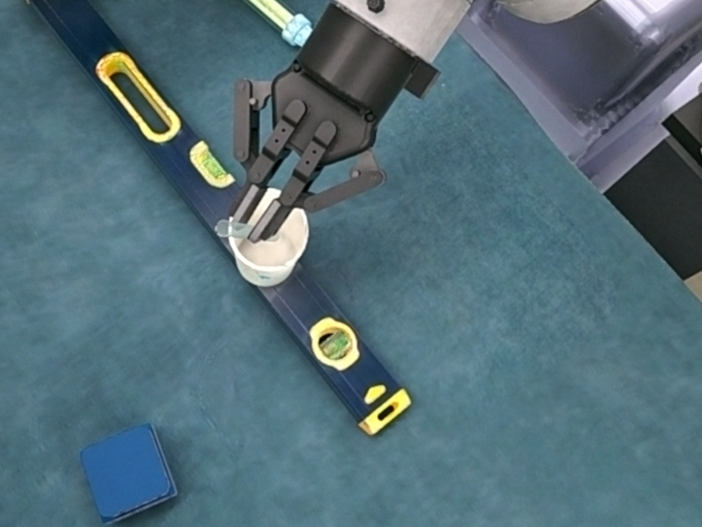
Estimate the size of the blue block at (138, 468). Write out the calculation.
Real size ≈ 6.4 cm
Edges: (90, 488), (164, 458)
Size in pixels = √((164 - 90)² + (488 - 458)²) = 80 px
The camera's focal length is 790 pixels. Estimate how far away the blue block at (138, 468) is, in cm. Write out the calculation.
Depth = focal length · real size / size in pixels = 790 · 6.4 / 80 = 63.2 cm
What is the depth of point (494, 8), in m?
1.042
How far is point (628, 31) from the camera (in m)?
0.875
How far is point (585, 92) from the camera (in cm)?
98.5
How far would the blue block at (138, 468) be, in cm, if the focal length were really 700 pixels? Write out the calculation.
Depth = focal length · real size / size in pixels = 700 · 6.4 / 80 = 56.0 cm
